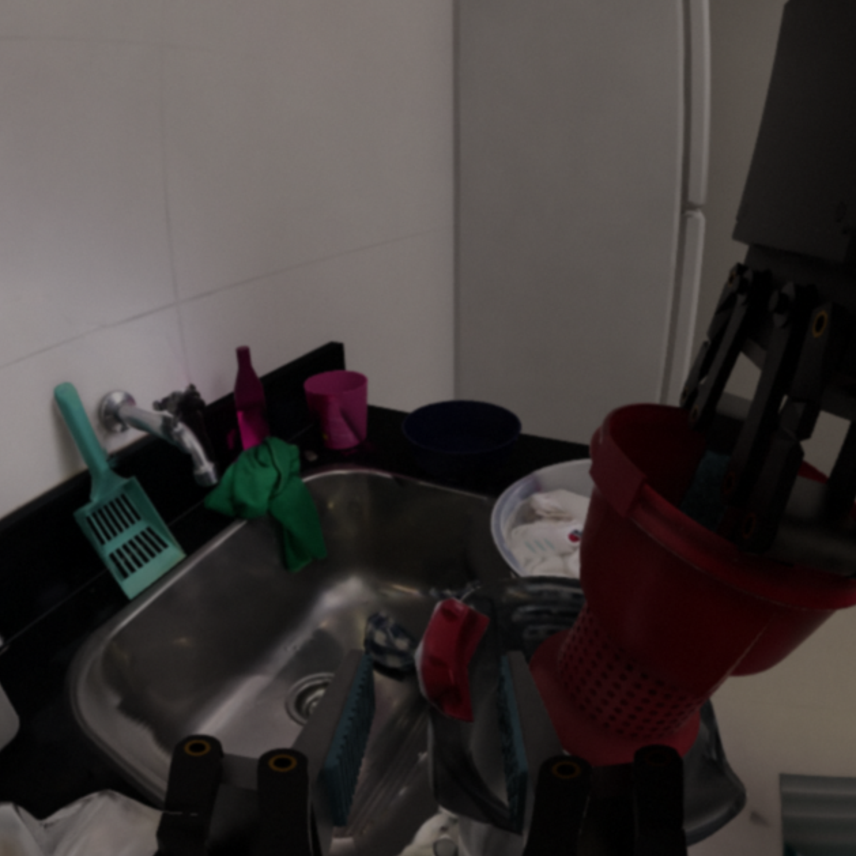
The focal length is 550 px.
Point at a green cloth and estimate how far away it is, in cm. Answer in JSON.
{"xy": [272, 464], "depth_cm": 68.0}
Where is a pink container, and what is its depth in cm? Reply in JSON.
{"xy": [344, 410], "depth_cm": 77.5}
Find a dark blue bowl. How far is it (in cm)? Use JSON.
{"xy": [459, 434], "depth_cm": 82.6}
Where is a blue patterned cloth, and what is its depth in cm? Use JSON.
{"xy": [398, 655], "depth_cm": 65.0}
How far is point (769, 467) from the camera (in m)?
0.103
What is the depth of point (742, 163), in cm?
162.5
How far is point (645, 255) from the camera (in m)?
1.185
